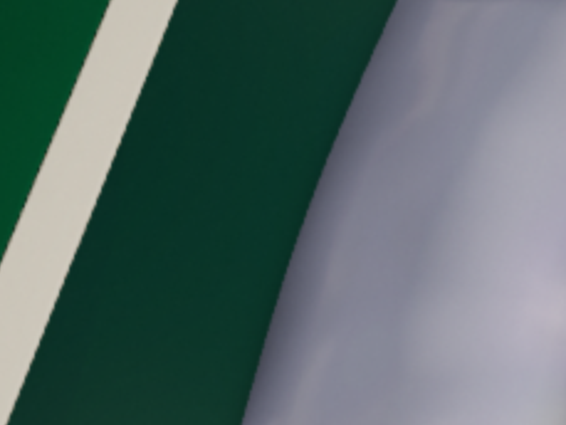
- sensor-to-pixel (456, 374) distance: 1.18 m
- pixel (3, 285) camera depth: 1.28 m
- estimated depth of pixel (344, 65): 1.31 m
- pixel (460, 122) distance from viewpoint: 1.24 m
